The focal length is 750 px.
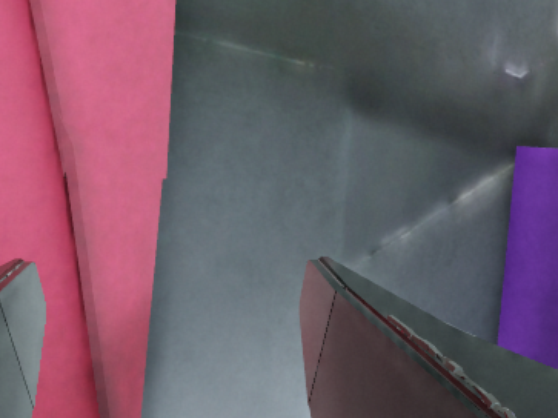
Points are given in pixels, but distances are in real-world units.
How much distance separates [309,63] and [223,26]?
29mm

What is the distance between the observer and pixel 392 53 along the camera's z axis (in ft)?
0.704

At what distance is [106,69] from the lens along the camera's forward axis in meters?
0.148

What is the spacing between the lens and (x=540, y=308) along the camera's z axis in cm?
25.0

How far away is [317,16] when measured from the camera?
0.195 metres

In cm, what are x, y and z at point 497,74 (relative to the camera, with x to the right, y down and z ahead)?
(6.9, -4.3, 24.7)

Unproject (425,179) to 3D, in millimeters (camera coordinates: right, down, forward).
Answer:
(43, -9, 230)

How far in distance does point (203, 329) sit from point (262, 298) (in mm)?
19

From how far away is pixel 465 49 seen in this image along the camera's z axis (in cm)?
23.5

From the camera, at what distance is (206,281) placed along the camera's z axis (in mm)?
182

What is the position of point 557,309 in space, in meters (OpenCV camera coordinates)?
(0.085, 0.030, 0.245)

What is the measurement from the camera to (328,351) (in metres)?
0.087

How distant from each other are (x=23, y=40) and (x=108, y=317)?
0.193 feet

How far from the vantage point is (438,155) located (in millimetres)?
232

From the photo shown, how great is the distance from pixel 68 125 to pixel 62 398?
57 mm

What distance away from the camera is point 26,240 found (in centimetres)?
14.6
